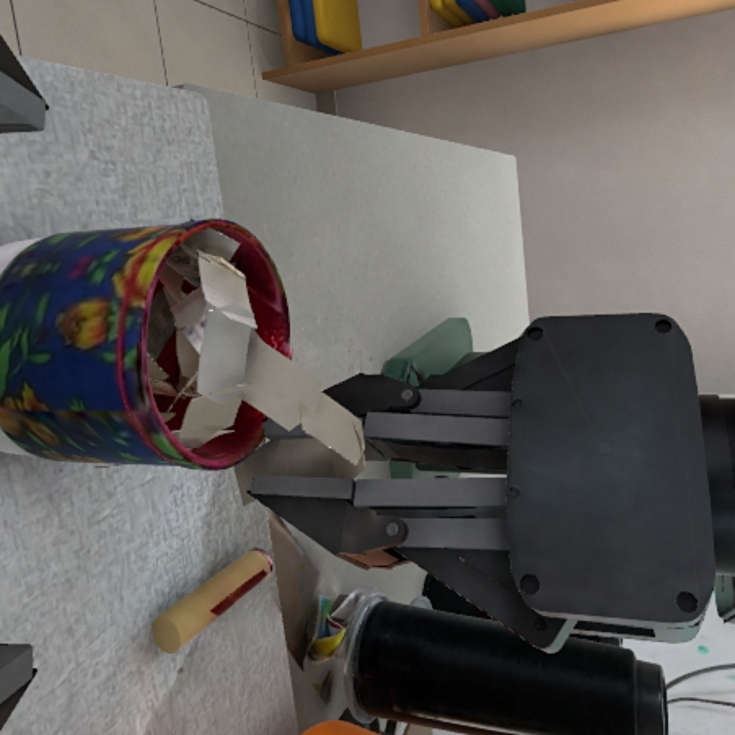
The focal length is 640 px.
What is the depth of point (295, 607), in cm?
43.5
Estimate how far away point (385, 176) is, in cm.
63.0
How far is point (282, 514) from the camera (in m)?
0.204
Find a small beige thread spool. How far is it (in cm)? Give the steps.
Pixel: (232, 577)
Endpoints: (156, 643), (267, 553)
Apparent size = sqrt((267 - 156)^2 + (643 - 553)^2) = 143 px
Actual size: about 7.1 cm
Depth = focal length * actual size / apparent size = 640 * 7.1 / 143 = 31.8 cm
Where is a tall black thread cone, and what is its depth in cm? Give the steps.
Pixel: (540, 691)
Endpoints: (353, 653), (667, 712)
Apparent size = sqrt((667 - 353)^2 + (712 - 653)^2) = 319 px
Actual size: about 18.7 cm
Depth = focal length * actual size / apparent size = 640 * 18.7 / 319 = 37.5 cm
